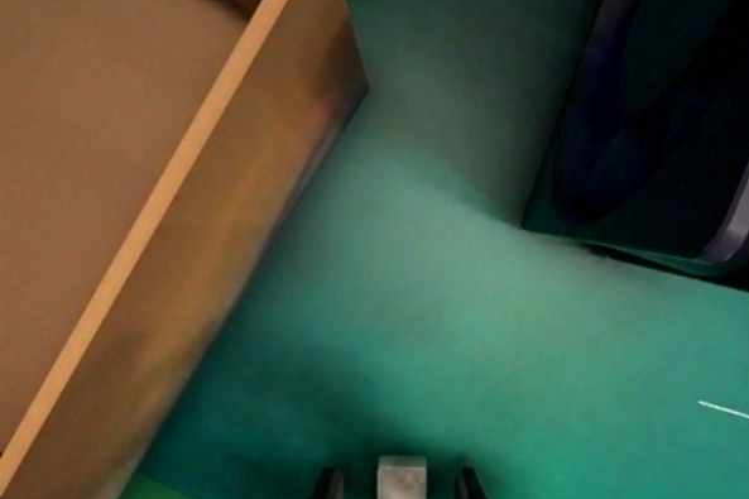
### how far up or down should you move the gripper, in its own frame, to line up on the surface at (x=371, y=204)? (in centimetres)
up by 10.7

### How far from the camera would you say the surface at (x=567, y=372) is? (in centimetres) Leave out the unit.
21.7

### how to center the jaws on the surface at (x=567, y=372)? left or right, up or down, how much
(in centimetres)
right by 6.6, up by 4.2

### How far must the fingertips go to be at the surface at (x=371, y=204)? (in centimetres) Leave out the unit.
10.8

